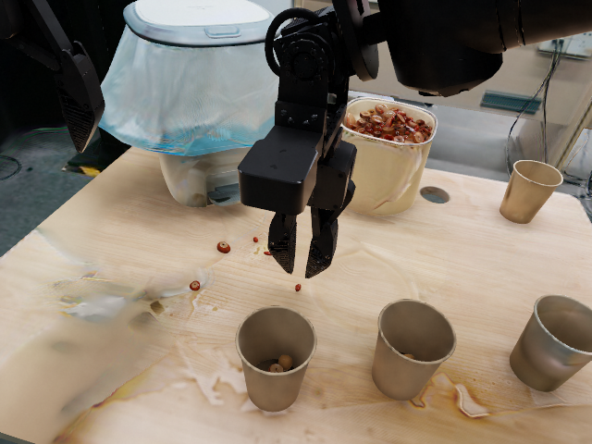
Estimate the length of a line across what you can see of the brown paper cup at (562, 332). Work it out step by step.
Actual span ≈ 10.3 cm
Endpoints: (535, 390), (578, 300)
Apparent span = sqrt((578 - 535)^2 + (390 - 300)^2) = 100 px
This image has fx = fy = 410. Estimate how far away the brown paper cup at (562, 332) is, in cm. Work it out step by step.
Distance = focal length * actual span / apparent span = 410 * 10.3 / 100 = 42.2 cm
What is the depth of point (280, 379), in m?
0.340
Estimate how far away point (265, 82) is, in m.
0.516
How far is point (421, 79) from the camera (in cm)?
28.7
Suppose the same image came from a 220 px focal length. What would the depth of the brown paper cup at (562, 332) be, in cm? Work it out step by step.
Distance = focal length * actual span / apparent span = 220 * 10.3 / 100 = 22.7 cm
